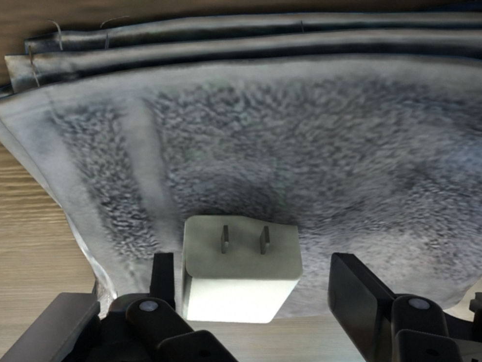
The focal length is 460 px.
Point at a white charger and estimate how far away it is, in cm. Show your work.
Location: (238, 256)
Endpoints: (181, 266), (303, 271)
Apparent span = √((303 - 181)² + (271 - 266)²) = 122 px
Physical span ≈ 3.8 cm
Distance = focal length · physical span / apparent span = 460 · 3.8 / 122 = 14.3 cm
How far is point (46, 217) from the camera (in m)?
0.202
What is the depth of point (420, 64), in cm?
9.5
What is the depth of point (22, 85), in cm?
11.7
